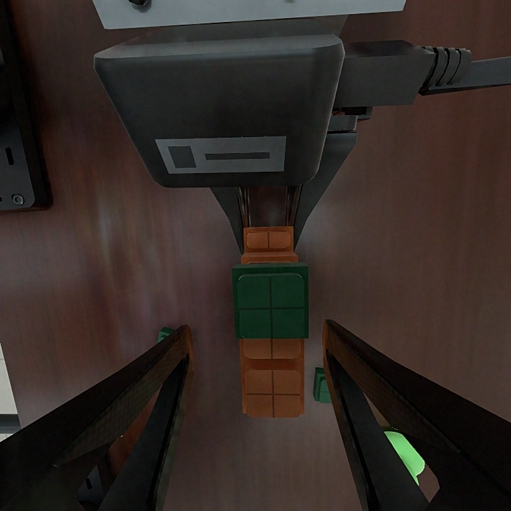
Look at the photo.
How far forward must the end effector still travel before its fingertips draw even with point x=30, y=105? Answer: 160 mm
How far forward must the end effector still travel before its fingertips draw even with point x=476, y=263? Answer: 96 mm
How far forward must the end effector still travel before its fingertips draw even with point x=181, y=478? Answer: 47 mm
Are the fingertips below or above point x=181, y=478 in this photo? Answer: above
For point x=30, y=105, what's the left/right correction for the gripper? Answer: left by 206 mm
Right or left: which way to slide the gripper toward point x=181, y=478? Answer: left
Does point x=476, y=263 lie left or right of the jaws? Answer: right
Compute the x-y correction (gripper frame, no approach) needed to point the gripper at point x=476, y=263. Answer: right by 206 mm, down by 11 mm
